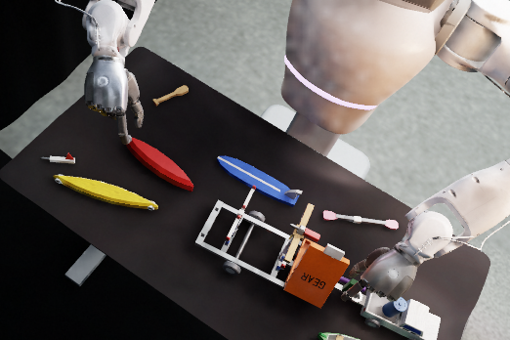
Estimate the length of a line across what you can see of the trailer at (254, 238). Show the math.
Real size ≈ 35.2 cm
Edge pixels: (213, 208), (329, 294)
Size in the image = √((329 − 213)² + (294 − 208)²) = 144 px
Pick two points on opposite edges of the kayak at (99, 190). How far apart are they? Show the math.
Real size ≈ 26.9 cm
Edge pixels: (53, 177), (157, 207)
Size in the image = √((157 − 53)² + (207 − 177)²) = 108 px
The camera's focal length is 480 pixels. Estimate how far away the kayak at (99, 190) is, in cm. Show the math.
Depth = focal length × real size / size in the image = 480 × 26.9 / 108 = 119.6 cm
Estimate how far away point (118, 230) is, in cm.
118.3
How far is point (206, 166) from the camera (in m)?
1.305
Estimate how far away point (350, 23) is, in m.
0.995
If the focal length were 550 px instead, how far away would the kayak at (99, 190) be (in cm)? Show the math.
Depth = focal length × real size / size in the image = 550 × 26.9 / 108 = 137.0 cm
